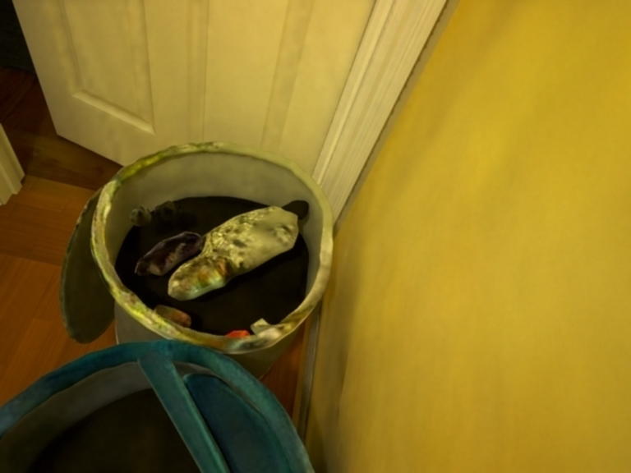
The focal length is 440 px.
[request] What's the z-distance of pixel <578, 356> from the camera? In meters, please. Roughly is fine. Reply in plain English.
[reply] Its depth is about 0.27 m.
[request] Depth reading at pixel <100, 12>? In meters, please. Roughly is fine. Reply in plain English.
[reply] Close to 0.96 m.
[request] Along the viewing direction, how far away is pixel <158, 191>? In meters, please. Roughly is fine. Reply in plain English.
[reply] Roughly 0.96 m.
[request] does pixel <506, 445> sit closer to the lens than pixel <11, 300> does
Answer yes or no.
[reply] yes
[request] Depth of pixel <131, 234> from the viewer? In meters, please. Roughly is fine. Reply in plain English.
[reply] The camera is 0.95 m from pixel <131, 234>.
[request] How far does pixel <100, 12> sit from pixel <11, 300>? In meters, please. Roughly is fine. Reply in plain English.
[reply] approx 0.72 m
